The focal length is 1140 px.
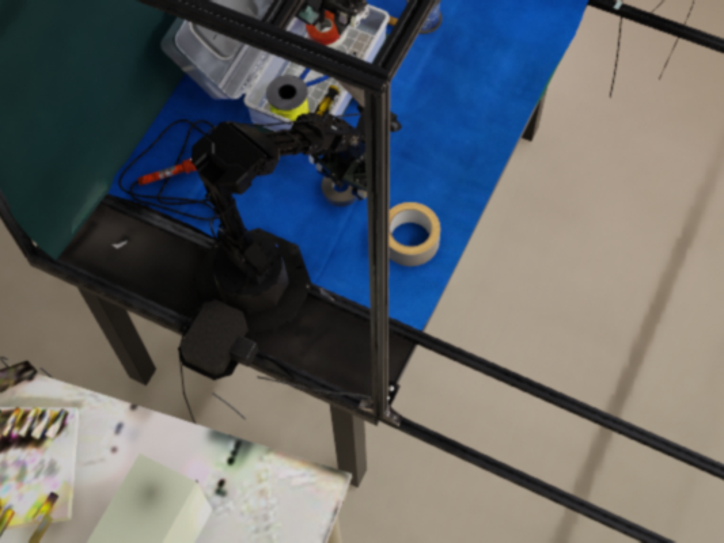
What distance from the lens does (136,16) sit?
213.3 centimetres

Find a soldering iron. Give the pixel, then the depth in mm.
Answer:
[188,163], 2203 mm

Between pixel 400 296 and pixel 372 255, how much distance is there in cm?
69.0

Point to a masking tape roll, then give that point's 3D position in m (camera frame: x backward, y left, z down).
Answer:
(421, 219), at (-2.141, -0.112, -0.098)

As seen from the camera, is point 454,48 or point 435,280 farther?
point 454,48

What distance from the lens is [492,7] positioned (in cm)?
238.3

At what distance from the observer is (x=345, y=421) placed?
225.6 centimetres

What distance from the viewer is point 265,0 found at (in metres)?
2.339

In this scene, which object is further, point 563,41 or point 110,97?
point 563,41

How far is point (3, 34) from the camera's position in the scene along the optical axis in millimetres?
1767

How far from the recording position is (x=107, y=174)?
7.209ft

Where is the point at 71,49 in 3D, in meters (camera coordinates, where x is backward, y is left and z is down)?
(-1.968, 0.503, -0.384)

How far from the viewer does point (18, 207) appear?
2.012 metres

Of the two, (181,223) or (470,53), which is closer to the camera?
(181,223)

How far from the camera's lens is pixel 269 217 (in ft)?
7.145

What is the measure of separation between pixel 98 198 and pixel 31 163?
7.75 inches

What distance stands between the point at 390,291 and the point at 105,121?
634 millimetres

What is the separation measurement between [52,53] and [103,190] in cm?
33.9

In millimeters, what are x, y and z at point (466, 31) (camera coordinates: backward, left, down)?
(-2358, -216, -495)
